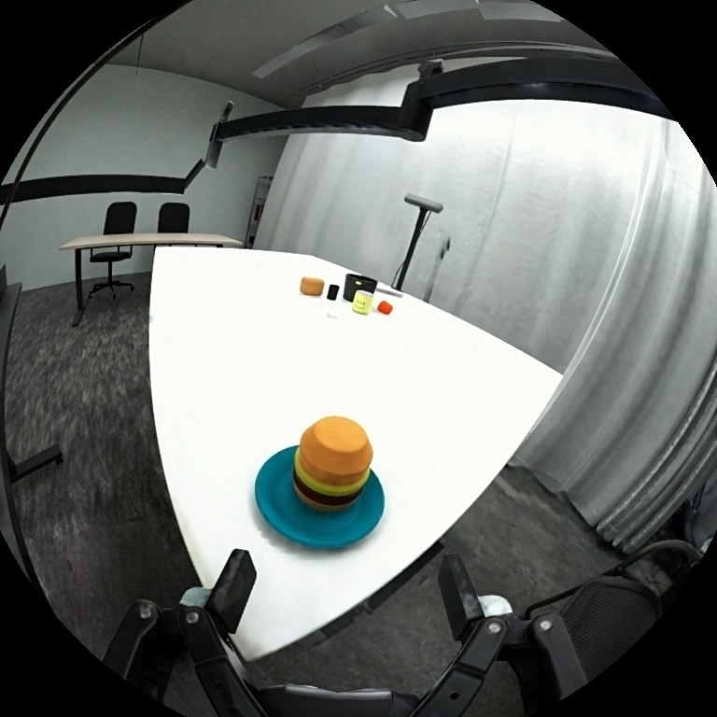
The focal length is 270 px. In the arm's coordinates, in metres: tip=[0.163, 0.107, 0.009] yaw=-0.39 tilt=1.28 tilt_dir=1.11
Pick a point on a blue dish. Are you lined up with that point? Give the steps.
Blue dish: at (290, 521)
Going straight down, the gripper lands at: (328, 579)
Offset right in the image ≈ -0.030 m
Offset up in the image ≈ 0.039 m
Image right, in the arm's axes = (cos(yaw), sin(yaw)) = (cos(-0.39), sin(-0.39)) = (0.925, -0.380)
Image up, in the arm's axes = (-sin(yaw), cos(yaw)) = (0.380, 0.925)
Move = offset right × image right + offset up × image up = -0.030 × (0.925, -0.380) + 0.039 × (0.380, 0.925) = (-0.013, 0.047) m
New position = tip + move = (0.163, 0.107) + (-0.013, 0.047) = (0.150, 0.154) m
Distance to move = √((-0.013)² + 0.047²) = 0.049 m
Lined up (within 0.02 m)? 0.049 ≥ 0.02, so no
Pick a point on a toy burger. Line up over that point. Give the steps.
Toy burger: at (324, 478)
Going straight down, the gripper lands at: (328, 579)
Offset right in the image ≈ -0.013 m
Offset up in the image ≈ 0.051 m
Image right, in the arm's axes = (cos(yaw), sin(yaw)) = (cos(-0.39), sin(-0.39)) = (0.925, -0.380)
Image up, in the arm's axes = (-sin(yaw), cos(yaw)) = (0.380, 0.925)
Move = offset right × image right + offset up × image up = -0.013 × (0.925, -0.380) + 0.051 × (0.380, 0.925) = (0.007, 0.052) m
New position = tip + move = (0.163, 0.107) + (0.007, 0.052) = (0.170, 0.159) m
Distance to move = √(0.007² + 0.052²) = 0.052 m
Lined up to begin with (within 0.02 m)? 0.052 ≥ 0.02, so no
